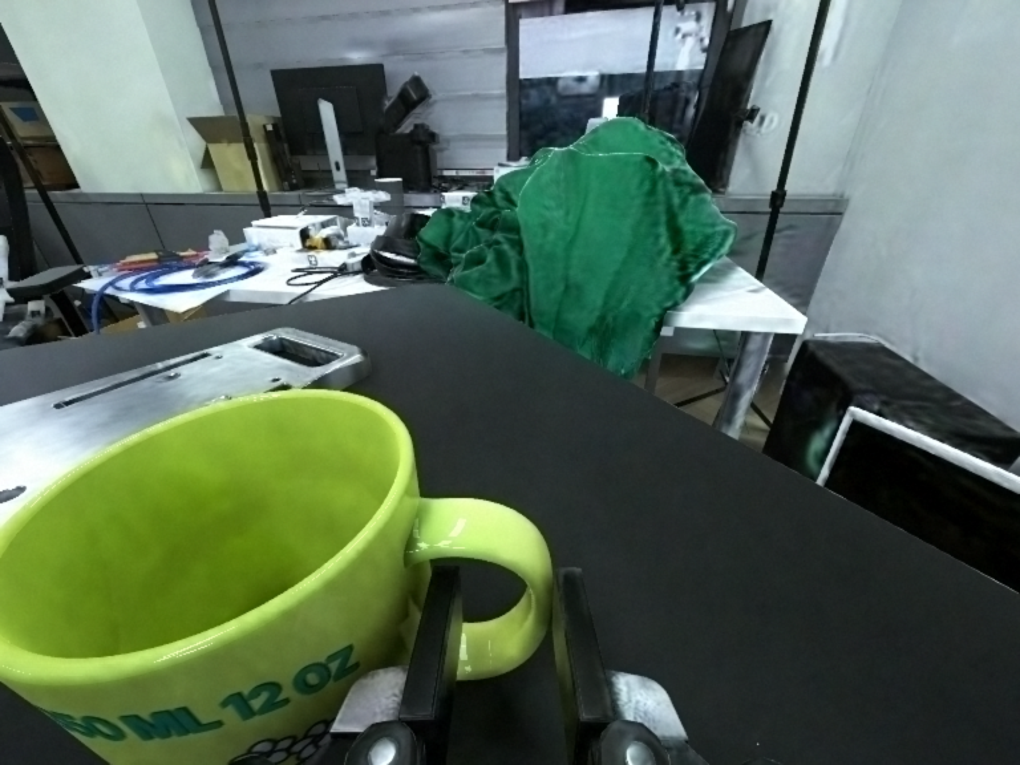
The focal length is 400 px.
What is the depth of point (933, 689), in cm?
13.7
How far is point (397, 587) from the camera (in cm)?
9.4
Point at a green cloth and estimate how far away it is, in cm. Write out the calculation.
Position in the image: (587, 203)
Opposite edges: (507, 172), (682, 302)
Span in pixels = √((682 - 507)² + (302 - 172)²) = 218 px
True span ≈ 33.0 cm
Depth = focal length · true span / span in pixels = 400 · 33.0 / 218 = 60.6 cm
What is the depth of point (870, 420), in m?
0.657
